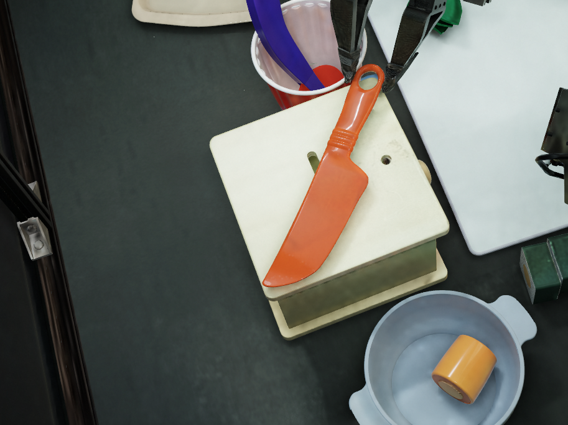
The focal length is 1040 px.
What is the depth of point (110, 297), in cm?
92.4
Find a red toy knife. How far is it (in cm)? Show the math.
Location: (316, 207)
Edge pixels: (315, 173), (362, 194)
Size in the image = sqrt((362 - 315)^2 + (194 - 173)^2) = 51 px
Physical size: about 4.1 cm
Depth = focal length * physical size / size in the image = 1040 * 4.1 / 51 = 83.6 cm
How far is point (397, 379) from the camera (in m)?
0.845
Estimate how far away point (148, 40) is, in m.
1.057
